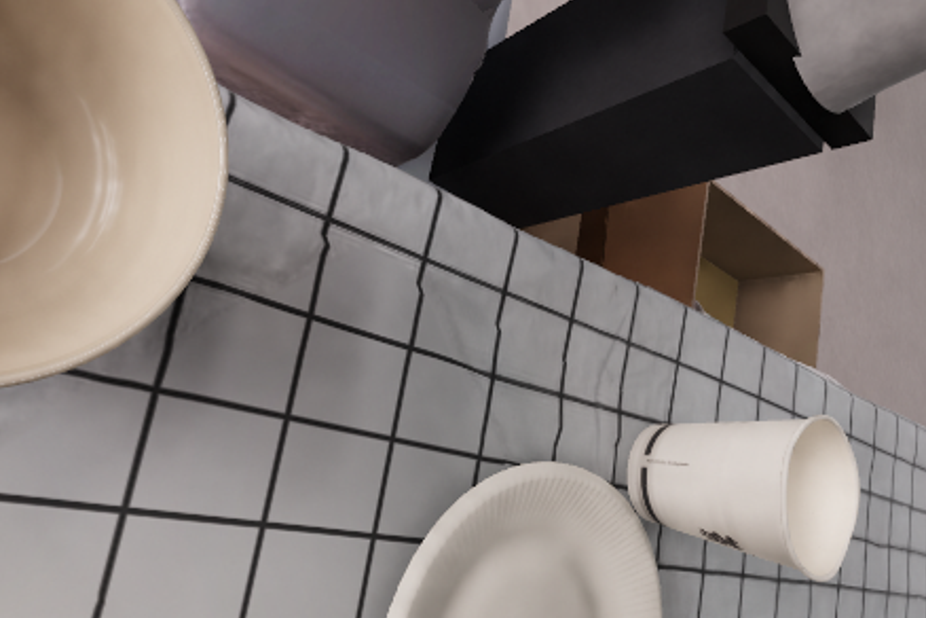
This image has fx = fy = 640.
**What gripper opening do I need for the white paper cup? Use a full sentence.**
The span of the white paper cup from edge to edge is 2.4 inches.

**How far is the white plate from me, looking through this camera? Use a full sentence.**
The white plate lies at roughly 11.0 inches from the camera.

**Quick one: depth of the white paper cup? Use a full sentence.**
From the viewpoint of this photo, the white paper cup is 11.9 inches away.

